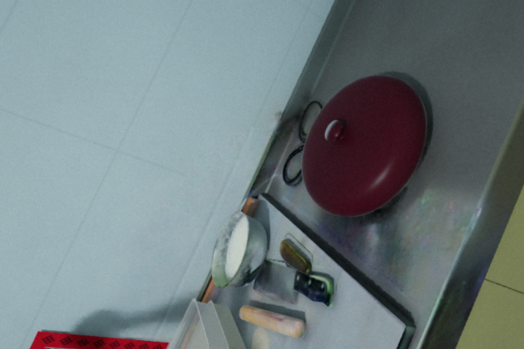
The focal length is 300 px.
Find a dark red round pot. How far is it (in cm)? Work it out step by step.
Pixel: (350, 167)
Endpoints: (330, 213), (398, 78)
Apparent span = √((398 − 330)² + (213 − 78)²) = 151 px
Real span ≈ 27.1 cm
Distance = focal length × real span ÷ apparent span = 300 × 27.1 ÷ 151 = 53.8 cm
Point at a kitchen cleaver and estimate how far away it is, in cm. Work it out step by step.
Pixel: (276, 274)
Endpoints: (290, 302), (301, 271)
Apparent span = √((301 − 290)² + (302 − 271)²) = 33 px
Real span ≈ 7.0 cm
Distance = focal length × real span ÷ apparent span = 300 × 7.0 ÷ 33 = 63.6 cm
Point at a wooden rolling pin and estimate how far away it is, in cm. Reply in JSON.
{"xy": [256, 315], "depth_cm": 64.0}
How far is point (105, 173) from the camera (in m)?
0.75
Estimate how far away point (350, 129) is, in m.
0.56
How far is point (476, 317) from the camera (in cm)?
50.5
